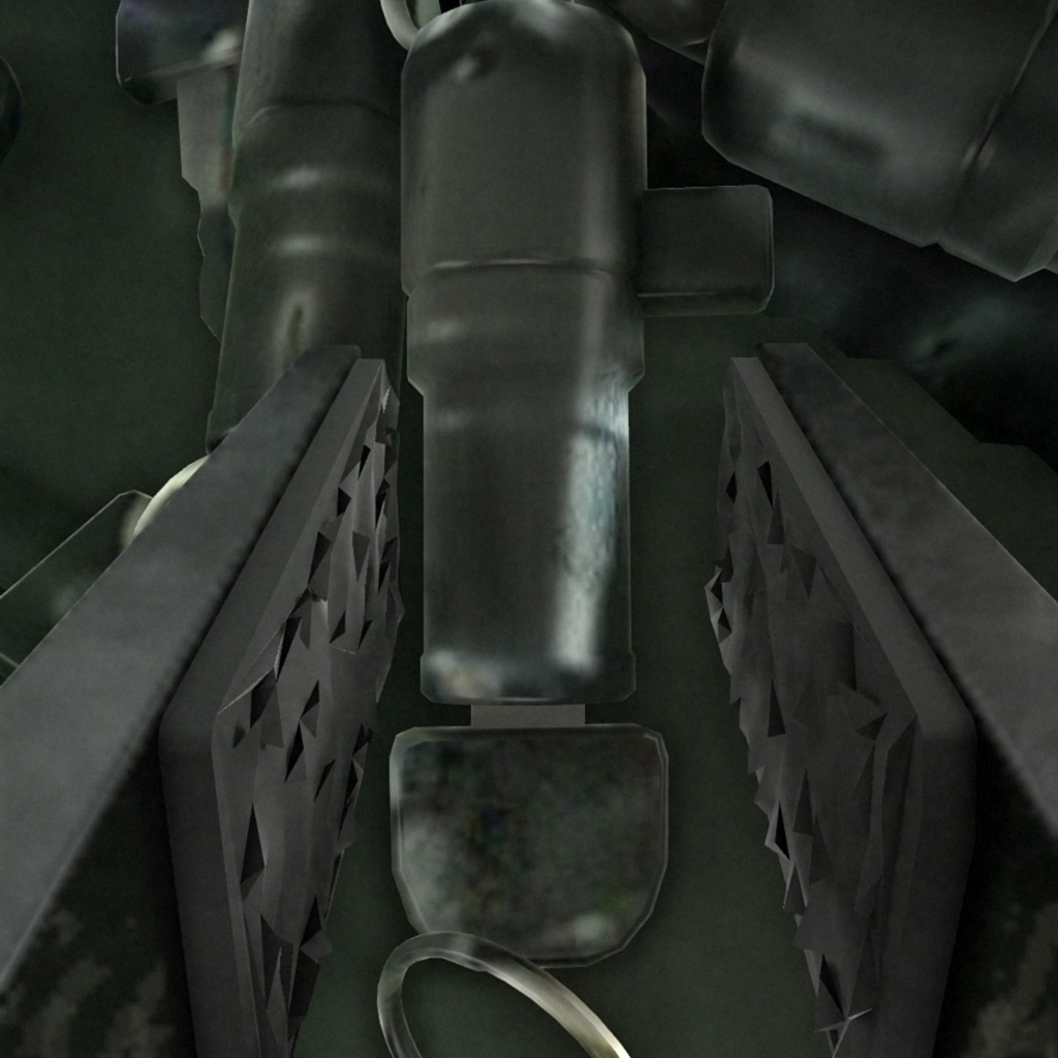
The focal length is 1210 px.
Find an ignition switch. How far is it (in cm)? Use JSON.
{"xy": [532, 282], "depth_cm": 9.4}
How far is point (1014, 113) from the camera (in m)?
0.088
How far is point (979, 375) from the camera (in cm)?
12.4
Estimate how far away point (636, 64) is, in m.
0.101
